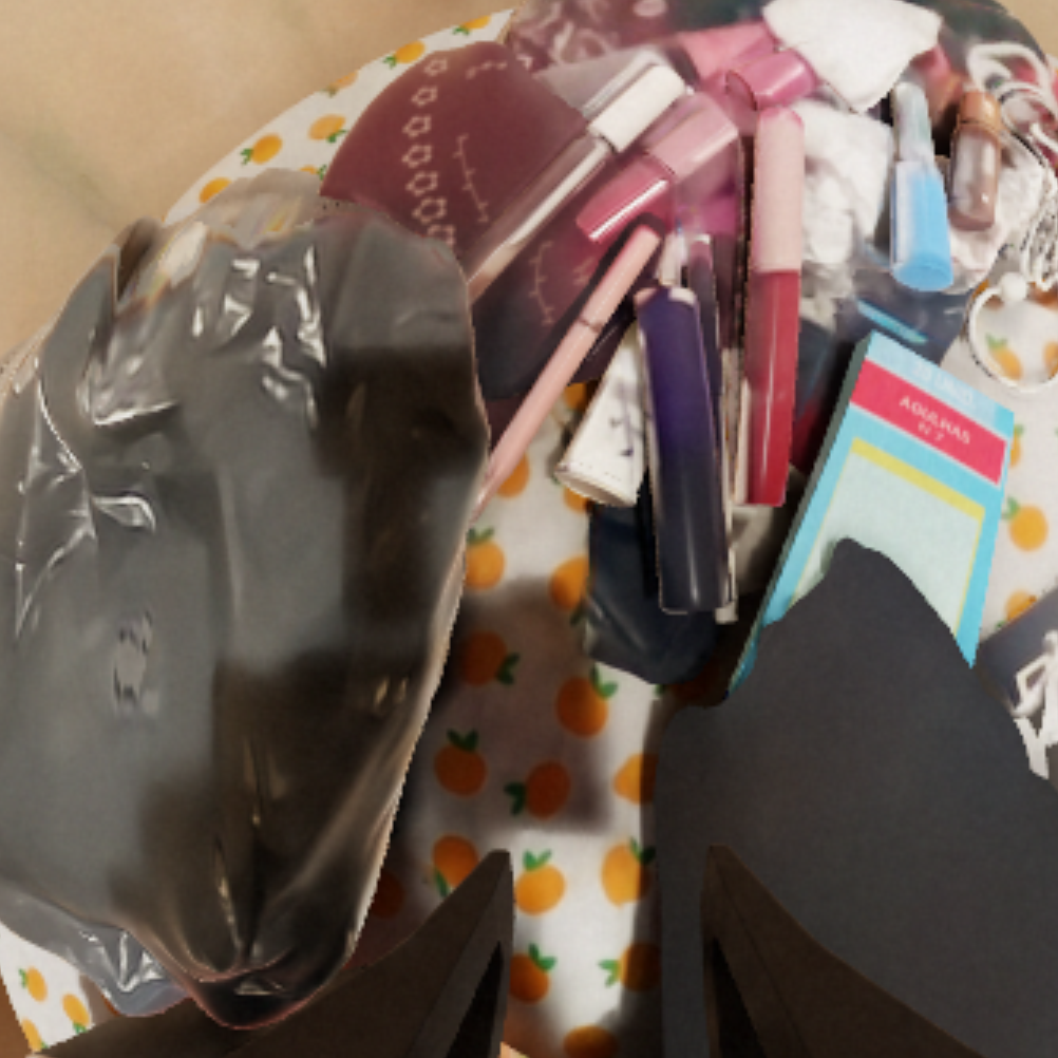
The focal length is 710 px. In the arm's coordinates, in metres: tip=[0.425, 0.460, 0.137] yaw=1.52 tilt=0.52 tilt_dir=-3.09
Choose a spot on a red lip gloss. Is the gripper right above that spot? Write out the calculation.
Red lip gloss: pixel (764, 467)
Spot straight below the gripper: (631, 781)
Offset right in the picture: about 0.038 m
Offset up in the picture: about 0.096 m
Picture right, in the arm's axes = (cos(yaw), sin(yaw)) = (cos(1.52), sin(1.52)) = (0.051, 0.999)
Picture up, in the arm's axes = (-sin(yaw), cos(yaw)) = (-0.999, 0.051)
Move = offset right * picture right + offset up * picture up = 0.038 * (0.051, 0.999) + 0.096 * (-0.999, 0.051) = (-0.094, 0.043) m
Target = tip + move = (0.425, 0.460) + (-0.094, 0.043) = (0.331, 0.503) m
Distance to move = sqrt((-0.094)^2 + 0.043^2) = 0.103 m
Lined up (within 0.02 m)? 0.103 >= 0.02, so no
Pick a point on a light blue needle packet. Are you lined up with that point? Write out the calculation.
Light blue needle packet: pixel (917, 445)
Spot straight below the gripper: (631, 781)
Offset right in the picture: about 0.089 m
Offset up in the picture: about 0.106 m
Picture right, in the arm's axes = (cos(yaw), sin(yaw)) = (cos(1.52), sin(1.52)) = (0.051, 0.999)
Picture up, in the arm's axes = (-sin(yaw), cos(yaw)) = (-0.999, 0.051)
Move = offset right * picture right + offset up * picture up = 0.089 * (0.051, 0.999) + 0.106 * (-0.999, 0.051) = (-0.101, 0.094) m
Target = tip + move = (0.425, 0.460) + (-0.101, 0.094) = (0.324, 0.554) m
Distance to move = sqrt((-0.101)^2 + 0.094^2) = 0.138 m
Lined up (within 0.02 m)? 0.138 >= 0.02, so no
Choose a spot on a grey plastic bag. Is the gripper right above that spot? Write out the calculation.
Grey plastic bag: pixel (96, 704)
Spot straight below the gripper: (631, 781)
Offset right in the picture: about -0.152 m
Offset up in the picture: about 0.017 m
Picture right, in the arm's axes = (cos(yaw), sin(yaw)) = (cos(1.52), sin(1.52)) = (0.051, 0.999)
Picture up, in the arm's axes = (-sin(yaw), cos(yaw)) = (-0.999, 0.051)
Move = offset right * picture right + offset up * picture up = -0.152 * (0.051, 0.999) + 0.017 * (-0.999, 0.051) = (-0.025, -0.151) m
Target = tip + move = (0.425, 0.460) + (-0.025, -0.151) = (0.400, 0.309) m
Distance to move = sqrt((-0.025)^2 + (-0.151)^2) = 0.153 m
Lined up (within 0.02 m)? 0.153 >= 0.02, so no
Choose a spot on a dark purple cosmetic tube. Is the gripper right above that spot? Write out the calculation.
Dark purple cosmetic tube: pixel (682, 505)
Spot straight below the gripper: (631, 781)
Offset right in the picture: about 0.014 m
Offset up in the picture: about 0.082 m
Picture right, in the arm's axes = (cos(yaw), sin(yaw)) = (cos(1.52), sin(1.52)) = (0.051, 0.999)
Picture up, in the arm's axes = (-sin(yaw), cos(yaw)) = (-0.999, 0.051)
Move = offset right * picture right + offset up * picture up = 0.014 * (0.051, 0.999) + 0.082 * (-0.999, 0.051) = (-0.081, 0.018) m
Target = tip + move = (0.425, 0.460) + (-0.081, 0.018) = (0.344, 0.478) m
Distance to move = sqrt((-0.081)^2 + 0.018^2) = 0.083 m
Lined up (within 0.02 m)? 0.083 >= 0.02, so no
